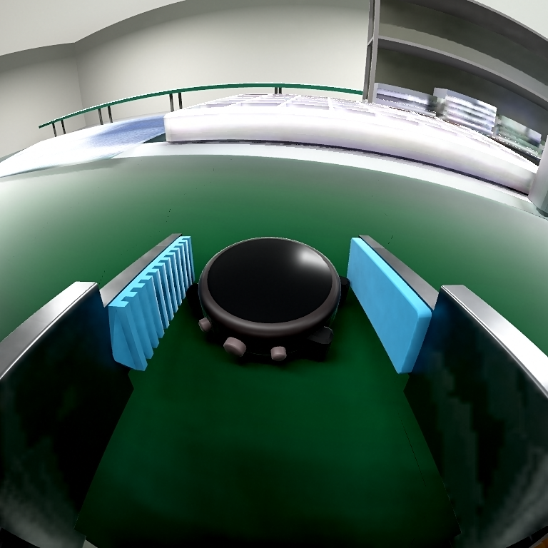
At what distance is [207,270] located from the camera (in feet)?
0.274

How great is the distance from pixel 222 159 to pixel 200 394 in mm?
204

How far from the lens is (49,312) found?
0.031m

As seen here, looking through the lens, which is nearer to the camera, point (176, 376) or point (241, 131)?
point (176, 376)

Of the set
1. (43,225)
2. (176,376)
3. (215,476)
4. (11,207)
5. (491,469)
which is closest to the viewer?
(491,469)

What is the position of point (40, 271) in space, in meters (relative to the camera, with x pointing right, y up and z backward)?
(-0.124, 0.001, -0.105)

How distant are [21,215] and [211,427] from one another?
248 mm

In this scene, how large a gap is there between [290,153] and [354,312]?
179 mm

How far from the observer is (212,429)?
0.199 feet

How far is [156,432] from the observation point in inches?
2.29

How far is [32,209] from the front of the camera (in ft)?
0.548

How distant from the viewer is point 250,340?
0.225 ft

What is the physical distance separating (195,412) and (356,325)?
5.8cm

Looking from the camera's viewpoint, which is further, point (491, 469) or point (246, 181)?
point (246, 181)

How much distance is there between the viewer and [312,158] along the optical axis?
21.8cm

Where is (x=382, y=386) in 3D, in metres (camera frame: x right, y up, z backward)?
(0.032, -0.033, -0.070)

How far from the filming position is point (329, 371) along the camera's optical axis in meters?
0.074

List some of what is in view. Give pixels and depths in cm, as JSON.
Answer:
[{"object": "black watch case", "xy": [258, 305], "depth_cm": 7.2}, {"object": "white compartment tray", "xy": [451, 146], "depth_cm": 19.9}]
